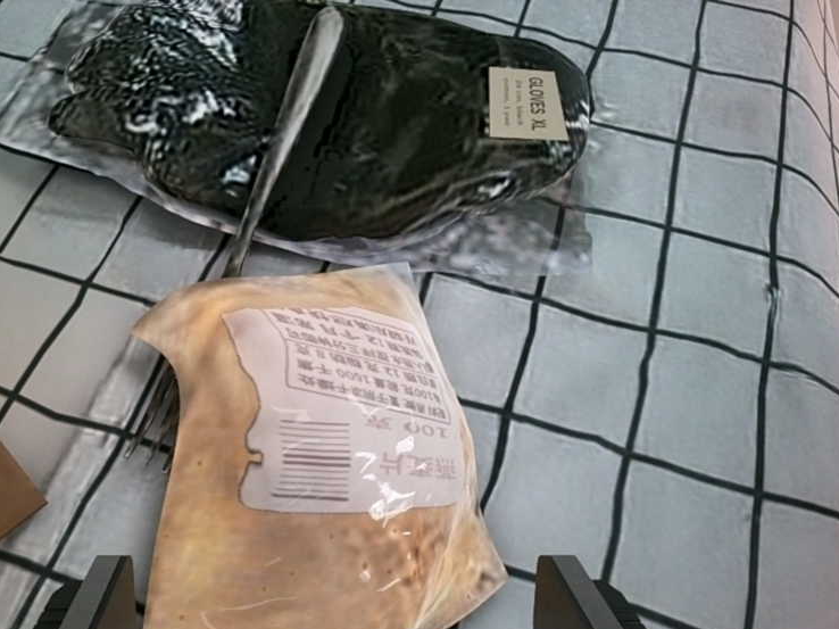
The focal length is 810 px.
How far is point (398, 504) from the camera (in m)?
0.187
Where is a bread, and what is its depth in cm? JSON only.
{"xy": [277, 396], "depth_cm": 20.5}
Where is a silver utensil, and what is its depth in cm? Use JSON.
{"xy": [333, 18], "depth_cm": 30.8}
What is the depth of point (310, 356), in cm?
21.1
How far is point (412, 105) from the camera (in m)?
0.299
